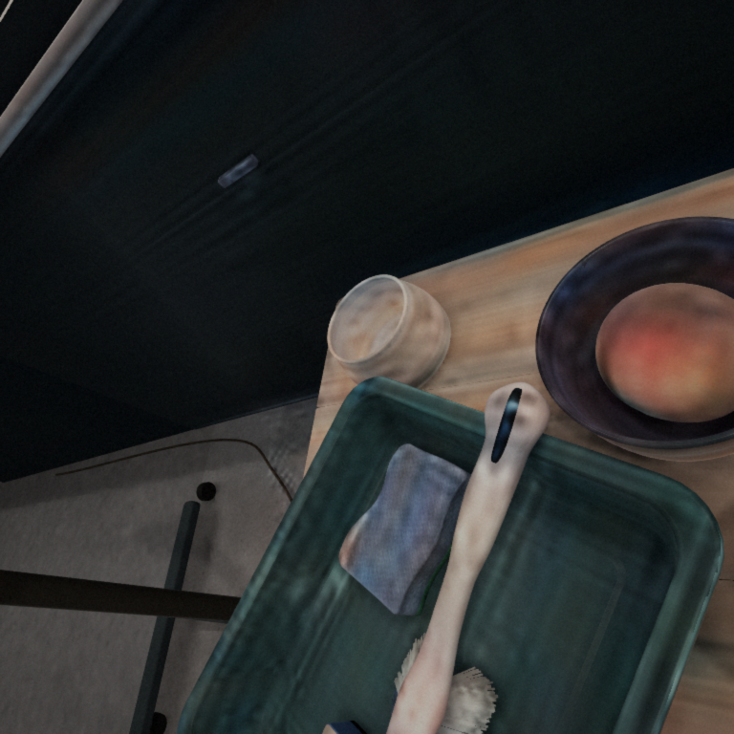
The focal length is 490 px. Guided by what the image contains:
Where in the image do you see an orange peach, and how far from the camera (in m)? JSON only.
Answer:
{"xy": [682, 336], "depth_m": 0.256}

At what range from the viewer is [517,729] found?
300mm

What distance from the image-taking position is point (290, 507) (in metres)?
0.412

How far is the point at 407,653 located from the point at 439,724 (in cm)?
7.2

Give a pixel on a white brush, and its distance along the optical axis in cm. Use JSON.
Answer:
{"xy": [442, 708], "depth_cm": 29.0}

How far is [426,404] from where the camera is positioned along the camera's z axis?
0.369 m

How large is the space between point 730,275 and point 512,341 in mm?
163

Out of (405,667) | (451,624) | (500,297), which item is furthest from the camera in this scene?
(500,297)

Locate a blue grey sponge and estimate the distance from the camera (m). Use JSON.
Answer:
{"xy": [420, 494], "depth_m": 0.375}

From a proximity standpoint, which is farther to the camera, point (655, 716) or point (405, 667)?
point (405, 667)

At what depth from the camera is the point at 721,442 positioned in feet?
0.758

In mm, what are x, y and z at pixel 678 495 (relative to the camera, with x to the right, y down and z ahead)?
(158, 65, 247)

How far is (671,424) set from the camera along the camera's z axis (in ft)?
1.034

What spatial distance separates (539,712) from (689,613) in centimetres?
12.8

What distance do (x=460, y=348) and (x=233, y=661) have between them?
1.075ft

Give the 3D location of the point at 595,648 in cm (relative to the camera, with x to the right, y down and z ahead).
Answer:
(13.8, 16.9, 29.4)

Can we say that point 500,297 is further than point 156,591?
No

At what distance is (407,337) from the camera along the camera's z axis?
42.9 centimetres

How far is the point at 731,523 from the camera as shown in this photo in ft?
0.927

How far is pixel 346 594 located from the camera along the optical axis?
415 millimetres

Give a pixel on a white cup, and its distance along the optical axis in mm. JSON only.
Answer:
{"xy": [405, 319], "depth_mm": 428}
